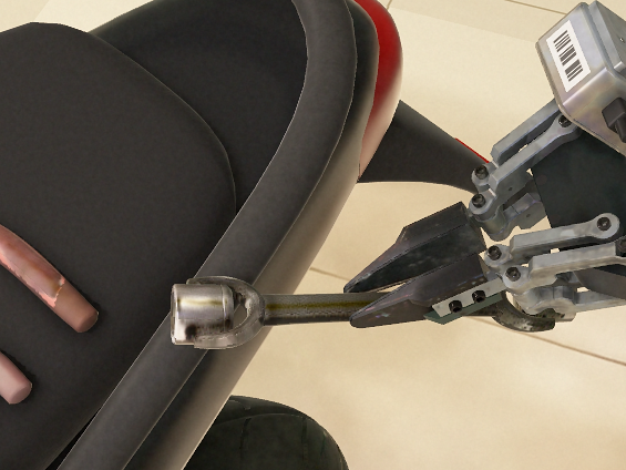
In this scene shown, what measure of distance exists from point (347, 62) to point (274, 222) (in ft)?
0.299

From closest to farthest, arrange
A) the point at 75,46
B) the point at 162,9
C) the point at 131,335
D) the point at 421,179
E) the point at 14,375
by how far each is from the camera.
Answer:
1. the point at 14,375
2. the point at 131,335
3. the point at 75,46
4. the point at 162,9
5. the point at 421,179

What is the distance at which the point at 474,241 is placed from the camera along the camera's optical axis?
607mm

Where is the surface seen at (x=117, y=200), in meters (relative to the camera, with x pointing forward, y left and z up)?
(0.706, 0.091, 0.016)

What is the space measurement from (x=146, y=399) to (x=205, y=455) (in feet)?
1.151

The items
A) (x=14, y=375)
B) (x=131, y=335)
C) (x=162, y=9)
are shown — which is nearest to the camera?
(x=14, y=375)

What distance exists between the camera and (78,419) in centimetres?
68.1

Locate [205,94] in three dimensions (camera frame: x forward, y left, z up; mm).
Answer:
(783, 55, 72)

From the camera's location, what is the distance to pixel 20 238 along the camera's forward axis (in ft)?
2.245

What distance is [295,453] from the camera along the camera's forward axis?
107.2cm

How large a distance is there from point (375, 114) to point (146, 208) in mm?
165

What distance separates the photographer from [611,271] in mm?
557

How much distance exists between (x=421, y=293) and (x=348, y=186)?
0.229m

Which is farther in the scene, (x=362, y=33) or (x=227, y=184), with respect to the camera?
(x=362, y=33)

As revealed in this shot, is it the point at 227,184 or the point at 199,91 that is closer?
the point at 227,184

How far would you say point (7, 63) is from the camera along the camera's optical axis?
76.3cm

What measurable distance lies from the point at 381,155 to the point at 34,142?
0.730ft

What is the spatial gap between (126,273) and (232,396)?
423 mm

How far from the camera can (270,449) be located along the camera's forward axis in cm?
105.0

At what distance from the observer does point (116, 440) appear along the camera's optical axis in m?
0.662

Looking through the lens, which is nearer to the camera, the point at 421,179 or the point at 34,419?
the point at 34,419

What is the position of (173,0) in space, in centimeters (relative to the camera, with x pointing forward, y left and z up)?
(83.0, 7.6, 12.8)

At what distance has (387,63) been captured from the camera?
0.824 m
